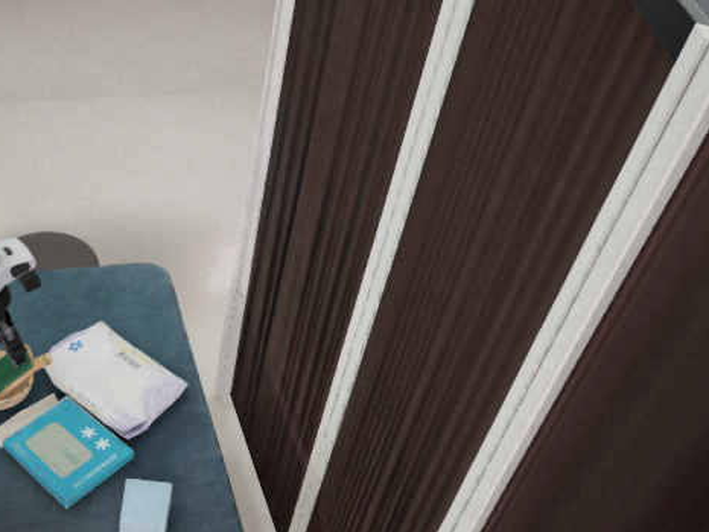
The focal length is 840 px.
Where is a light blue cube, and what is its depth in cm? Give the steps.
Location: (140, 513)
Edge pixels: (121, 508), (168, 513)
Apparent size = sqrt((168 - 121)^2 + (513 - 508)^2) = 47 px
Real size ≈ 7.2 cm
Depth = focal length * real size / apparent size = 840 * 7.2 / 47 = 128.7 cm
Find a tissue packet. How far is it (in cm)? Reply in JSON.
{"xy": [119, 382], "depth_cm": 146.9}
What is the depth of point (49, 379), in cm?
150.3
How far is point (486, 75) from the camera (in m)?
0.982
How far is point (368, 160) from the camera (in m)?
1.388
